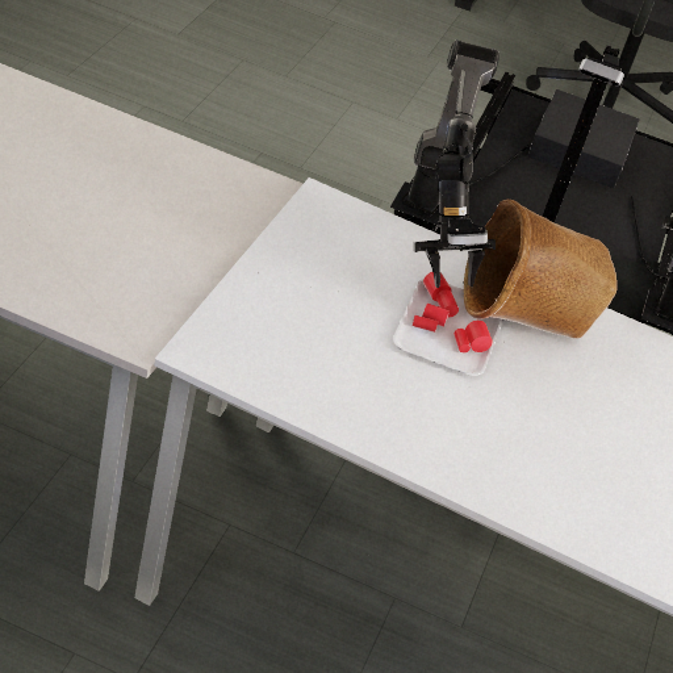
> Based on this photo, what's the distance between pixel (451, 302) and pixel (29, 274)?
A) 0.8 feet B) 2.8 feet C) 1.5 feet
B
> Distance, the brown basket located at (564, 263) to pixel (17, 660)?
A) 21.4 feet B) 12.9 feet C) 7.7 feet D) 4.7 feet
D
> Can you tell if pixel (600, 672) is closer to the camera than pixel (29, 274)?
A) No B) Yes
A
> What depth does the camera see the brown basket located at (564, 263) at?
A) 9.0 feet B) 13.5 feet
A
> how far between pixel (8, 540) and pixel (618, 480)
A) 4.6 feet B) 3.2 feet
A
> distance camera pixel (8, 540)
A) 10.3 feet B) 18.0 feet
A
